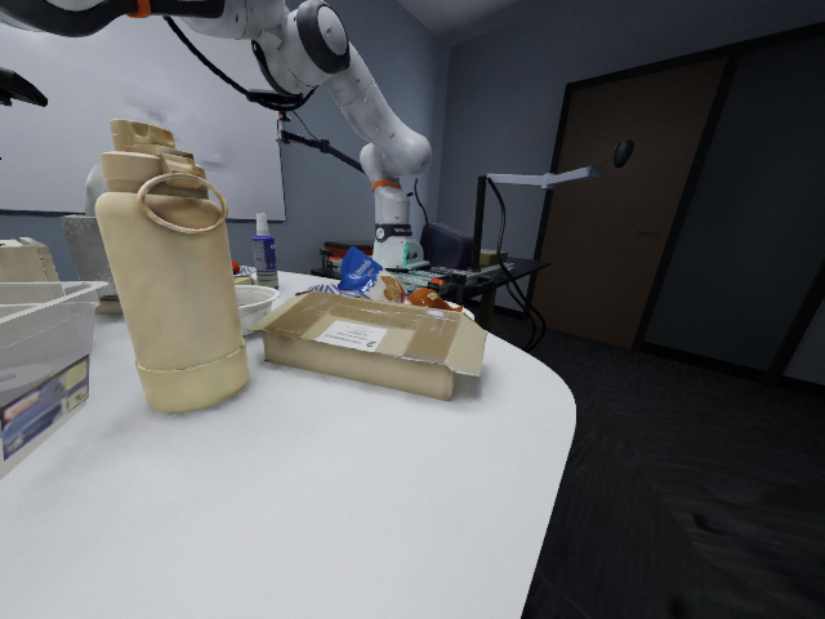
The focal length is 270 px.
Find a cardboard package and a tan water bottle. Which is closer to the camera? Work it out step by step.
Cardboard package: at (419, 334), depth ≈ 34.4 cm
Tan water bottle: at (192, 302), depth ≈ 25.1 cm
Depths: 25.1 < 34.4
Answer: tan water bottle
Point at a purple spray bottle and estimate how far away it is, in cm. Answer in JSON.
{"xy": [263, 270], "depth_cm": 69.9}
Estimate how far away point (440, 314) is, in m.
0.386
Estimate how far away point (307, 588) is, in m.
0.150
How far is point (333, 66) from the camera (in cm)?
54.1
